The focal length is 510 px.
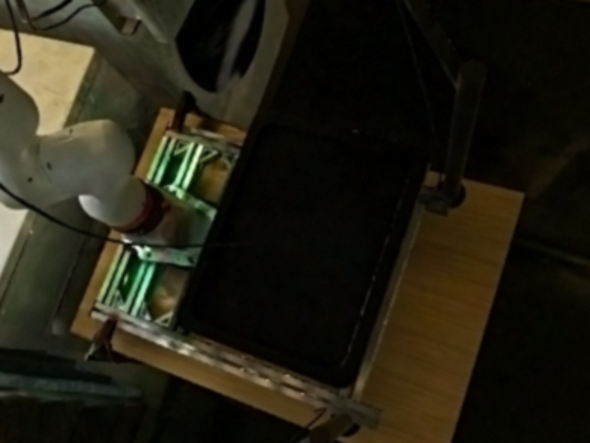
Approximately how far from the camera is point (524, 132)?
1.922 meters

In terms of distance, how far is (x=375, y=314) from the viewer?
884 millimetres

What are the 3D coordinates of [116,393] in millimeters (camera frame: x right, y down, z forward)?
(-638, 617, 1798)

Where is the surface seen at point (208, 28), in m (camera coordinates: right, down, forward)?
(-0.254, -0.568, 1.581)

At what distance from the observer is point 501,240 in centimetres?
105.2

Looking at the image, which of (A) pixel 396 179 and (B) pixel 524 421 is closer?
(A) pixel 396 179

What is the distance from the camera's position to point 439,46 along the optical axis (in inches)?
28.85

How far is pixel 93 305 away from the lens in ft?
3.947

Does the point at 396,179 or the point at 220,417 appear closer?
the point at 396,179

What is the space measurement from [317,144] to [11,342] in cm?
86.4

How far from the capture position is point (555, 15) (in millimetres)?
2027

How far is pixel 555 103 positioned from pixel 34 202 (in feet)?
5.931

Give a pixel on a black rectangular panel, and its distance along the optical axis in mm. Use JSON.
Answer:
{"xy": [320, 275], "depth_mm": 942}

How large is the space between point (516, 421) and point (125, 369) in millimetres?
1481

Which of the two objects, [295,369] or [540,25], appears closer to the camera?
[295,369]

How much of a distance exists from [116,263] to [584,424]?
153.4 centimetres

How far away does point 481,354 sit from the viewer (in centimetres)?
172.8

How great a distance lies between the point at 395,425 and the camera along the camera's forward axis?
995mm
